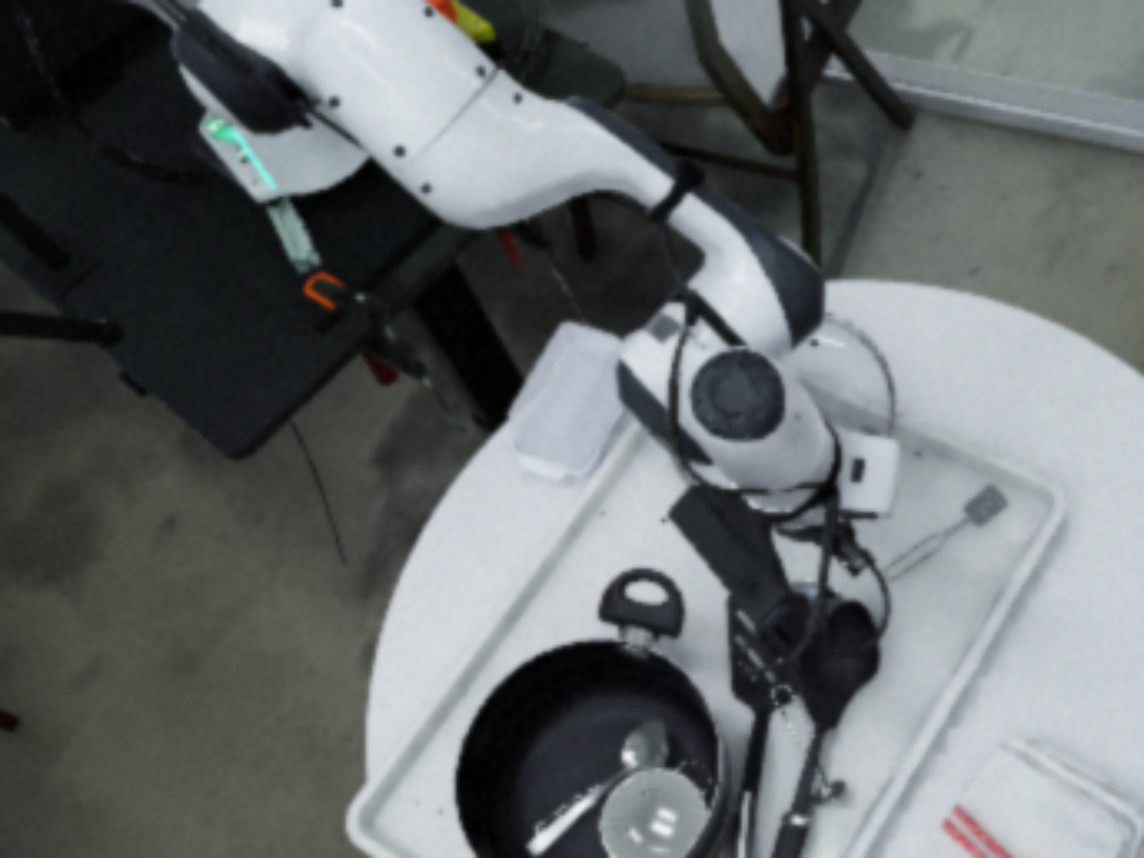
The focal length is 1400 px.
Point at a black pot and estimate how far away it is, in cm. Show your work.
Position in the image: (520, 759)
Edge pixels: (456, 816), (724, 734)
Apparent size = sqrt((724 - 456)^2 + (816 - 734)^2) = 280 px
Actual size ≈ 25.6 cm
Depth = focal length * actual size / apparent size = 1400 * 25.6 / 280 = 128.0 cm
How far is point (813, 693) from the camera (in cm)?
132.7
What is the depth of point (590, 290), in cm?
254.3
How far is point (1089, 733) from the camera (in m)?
1.270
